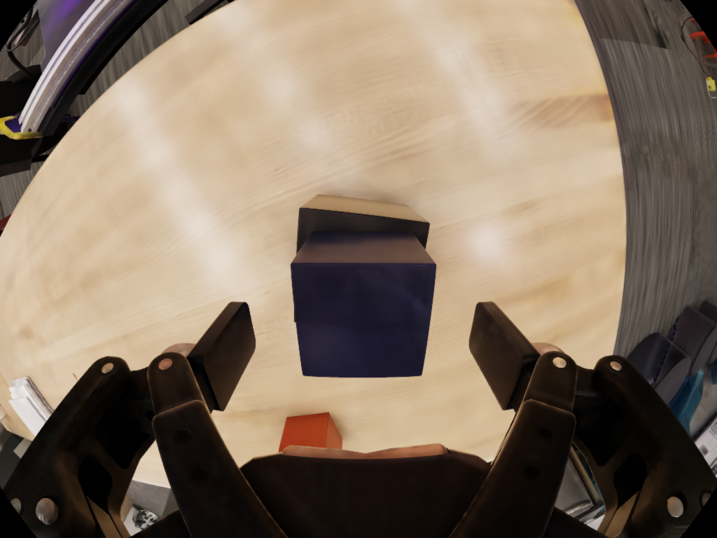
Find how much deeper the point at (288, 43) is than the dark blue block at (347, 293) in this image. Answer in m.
The point at (288, 43) sits 0.06 meters further back.
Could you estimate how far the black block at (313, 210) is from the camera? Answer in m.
Roughly 0.14 meters from the viewpoint.
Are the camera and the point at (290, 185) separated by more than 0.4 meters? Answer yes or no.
No.
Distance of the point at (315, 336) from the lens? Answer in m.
0.10 meters or so.
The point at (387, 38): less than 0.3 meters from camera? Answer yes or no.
Yes.
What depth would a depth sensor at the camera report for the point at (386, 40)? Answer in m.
Depth: 0.16 meters.
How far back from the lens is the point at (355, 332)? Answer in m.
Maybe 0.10 meters.
